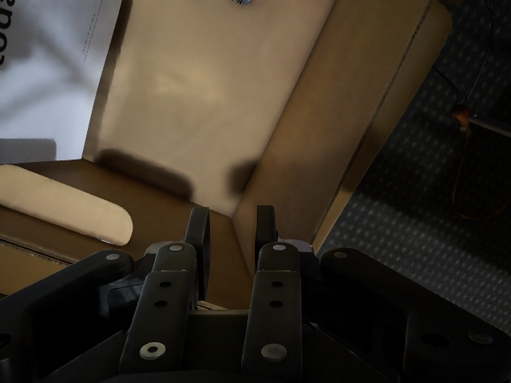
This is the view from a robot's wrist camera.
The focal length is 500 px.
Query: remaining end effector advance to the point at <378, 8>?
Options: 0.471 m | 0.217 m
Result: 0.217 m
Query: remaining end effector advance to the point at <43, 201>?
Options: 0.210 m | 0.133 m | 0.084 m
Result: 0.133 m
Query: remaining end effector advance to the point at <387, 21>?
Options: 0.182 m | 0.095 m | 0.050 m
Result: 0.182 m
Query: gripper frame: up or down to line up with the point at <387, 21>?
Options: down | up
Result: up
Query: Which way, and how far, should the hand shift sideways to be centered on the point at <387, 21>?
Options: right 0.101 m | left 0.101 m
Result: right 0.101 m
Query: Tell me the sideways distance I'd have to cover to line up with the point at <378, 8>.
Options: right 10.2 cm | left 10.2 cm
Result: right 10.2 cm
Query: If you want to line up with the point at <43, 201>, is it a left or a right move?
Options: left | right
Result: left
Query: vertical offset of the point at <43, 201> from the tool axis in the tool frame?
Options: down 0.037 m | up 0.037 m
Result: down 0.037 m
